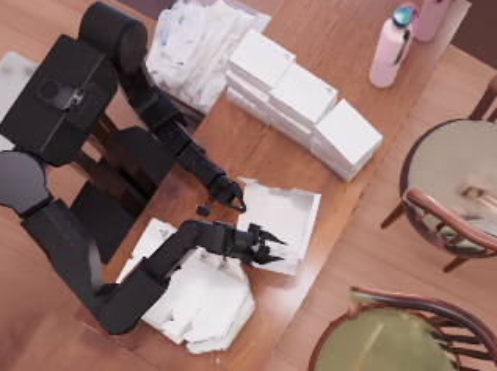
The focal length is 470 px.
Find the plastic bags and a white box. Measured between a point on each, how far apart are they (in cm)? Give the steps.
Plastic bags: at (179, 35), depth ≈ 180.7 cm
White box: at (304, 133), depth ≈ 142.0 cm
Gap in the image plane ≈ 67.3 cm
Depth gap = 180.7 - 142.0 = 38.7 cm
Distance = sqrt(gap in the image plane^2 + depth gap^2) = sqrt(67.3^2 + 38.7^2) = 77.6 cm
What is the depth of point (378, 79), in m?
1.545
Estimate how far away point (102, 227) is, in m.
1.997
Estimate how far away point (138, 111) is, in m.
1.400
